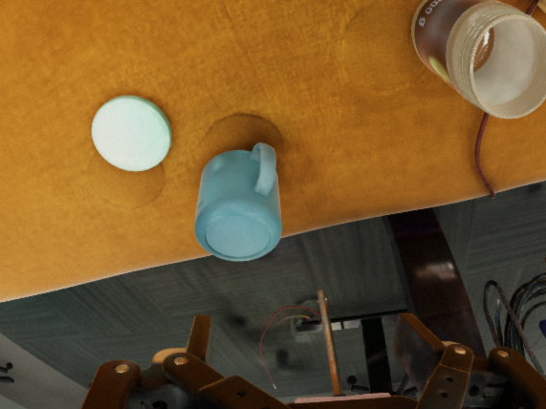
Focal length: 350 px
Input: I need the actual distance from pixel (490, 72) to the round lid @ (125, 136), not the on-screen one. Use m.
Output: 0.354
Input: I need the actual distance from the cylindrical container @ (503, 68) to pixel (269, 355), not the on-screen one. Use m.
Output: 1.659
Input: I need the actual distance from pixel (394, 67) to the blue mug @ (239, 187), not the on-screen one. Use m.
Output: 0.183
